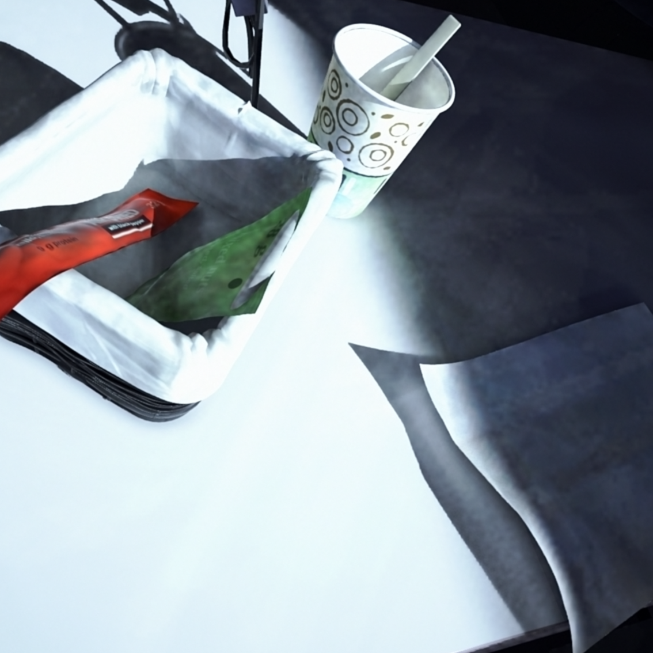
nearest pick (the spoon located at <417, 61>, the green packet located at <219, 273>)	green packet
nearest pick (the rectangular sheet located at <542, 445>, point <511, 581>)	point <511, 581>
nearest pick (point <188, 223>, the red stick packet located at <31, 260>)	red stick packet located at <31, 260>
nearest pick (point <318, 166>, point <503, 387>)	point <318, 166>
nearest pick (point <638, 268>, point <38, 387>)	point <38, 387>
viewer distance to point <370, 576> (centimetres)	35
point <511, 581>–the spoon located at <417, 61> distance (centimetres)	34
